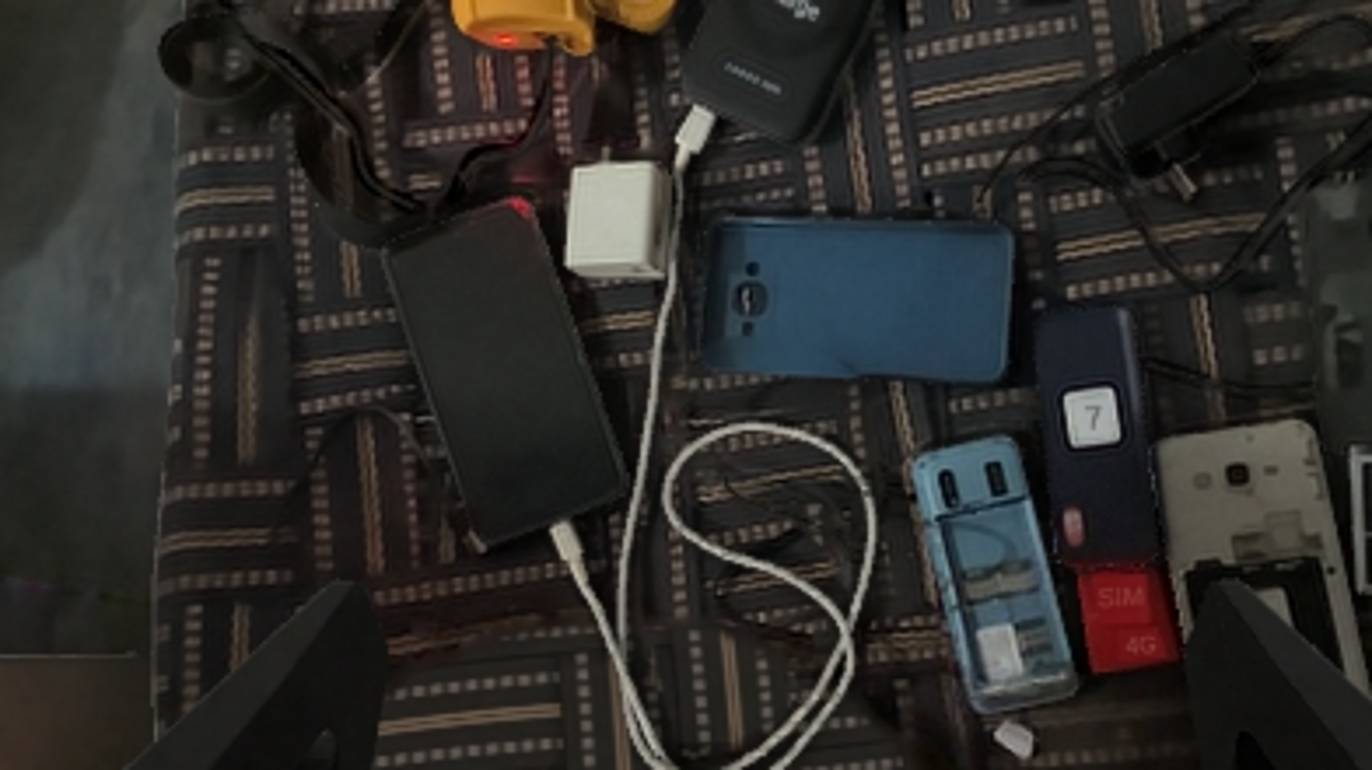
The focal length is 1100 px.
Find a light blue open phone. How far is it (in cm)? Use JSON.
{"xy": [943, 491], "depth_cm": 50.4}
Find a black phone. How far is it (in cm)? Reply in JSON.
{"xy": [456, 295], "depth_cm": 52.7}
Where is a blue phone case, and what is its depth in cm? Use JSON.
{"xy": [757, 306], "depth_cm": 51.9}
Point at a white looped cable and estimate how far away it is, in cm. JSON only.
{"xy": [631, 694], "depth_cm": 50.4}
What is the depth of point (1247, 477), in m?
0.480
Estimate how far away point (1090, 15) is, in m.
0.505
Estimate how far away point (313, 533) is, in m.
0.512
